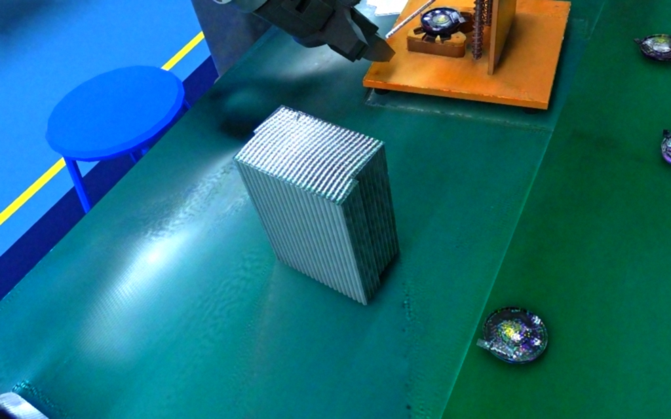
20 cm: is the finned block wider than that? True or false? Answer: False.
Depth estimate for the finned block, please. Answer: 34.9 cm.
